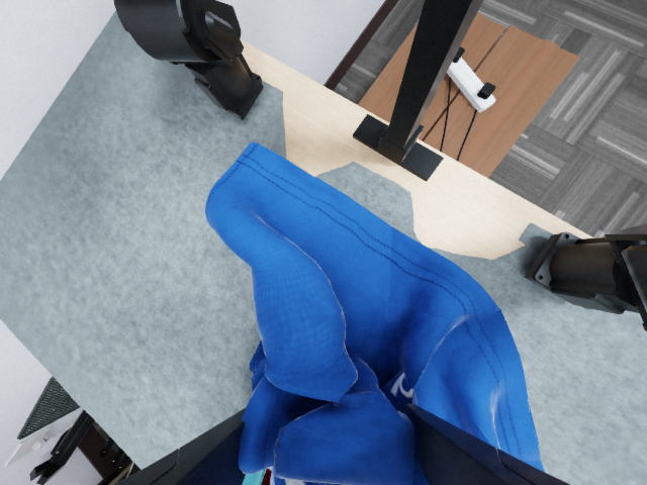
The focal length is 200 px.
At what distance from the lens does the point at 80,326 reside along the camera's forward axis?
13.28 inches

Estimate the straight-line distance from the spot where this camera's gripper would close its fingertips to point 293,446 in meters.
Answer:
0.03

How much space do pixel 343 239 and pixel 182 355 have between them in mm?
348

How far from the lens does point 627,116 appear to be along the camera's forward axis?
2.997ft

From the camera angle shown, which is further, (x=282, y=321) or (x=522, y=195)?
(x=522, y=195)

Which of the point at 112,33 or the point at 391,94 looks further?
the point at 391,94

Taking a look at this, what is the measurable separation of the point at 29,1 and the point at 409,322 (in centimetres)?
69.4

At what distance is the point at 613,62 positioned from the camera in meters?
0.94

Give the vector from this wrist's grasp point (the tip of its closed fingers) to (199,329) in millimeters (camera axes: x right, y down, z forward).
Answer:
(-194, 58, 218)

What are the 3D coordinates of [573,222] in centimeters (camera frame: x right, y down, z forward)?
(113.1, -8.9, 91.3)

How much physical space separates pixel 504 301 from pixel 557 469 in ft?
0.64

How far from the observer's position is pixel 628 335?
23.3cm

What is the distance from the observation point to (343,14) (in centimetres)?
85.7

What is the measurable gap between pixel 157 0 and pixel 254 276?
0.876ft

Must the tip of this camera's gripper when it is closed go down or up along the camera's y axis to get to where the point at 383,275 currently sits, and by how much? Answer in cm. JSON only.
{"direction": "up", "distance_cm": 5.7}

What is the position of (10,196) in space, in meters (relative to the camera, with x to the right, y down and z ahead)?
(-0.589, -0.087, 0.380)

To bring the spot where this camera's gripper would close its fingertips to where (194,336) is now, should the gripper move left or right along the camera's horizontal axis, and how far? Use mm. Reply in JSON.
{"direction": "left", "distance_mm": 202}

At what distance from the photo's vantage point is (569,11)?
98.0 centimetres

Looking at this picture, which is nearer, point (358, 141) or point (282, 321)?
point (282, 321)

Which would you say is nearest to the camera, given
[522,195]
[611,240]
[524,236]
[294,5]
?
[611,240]

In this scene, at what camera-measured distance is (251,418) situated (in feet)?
0.23

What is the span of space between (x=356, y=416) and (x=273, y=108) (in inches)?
14.87

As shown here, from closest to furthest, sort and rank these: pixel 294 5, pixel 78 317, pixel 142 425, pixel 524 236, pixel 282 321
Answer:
pixel 282 321, pixel 524 236, pixel 142 425, pixel 78 317, pixel 294 5

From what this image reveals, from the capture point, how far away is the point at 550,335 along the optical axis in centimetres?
24.4

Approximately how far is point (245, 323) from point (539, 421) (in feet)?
1.27

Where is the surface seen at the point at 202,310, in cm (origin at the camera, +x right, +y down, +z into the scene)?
(-18.5, 10.4, 30.9)

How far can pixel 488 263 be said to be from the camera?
0.26m
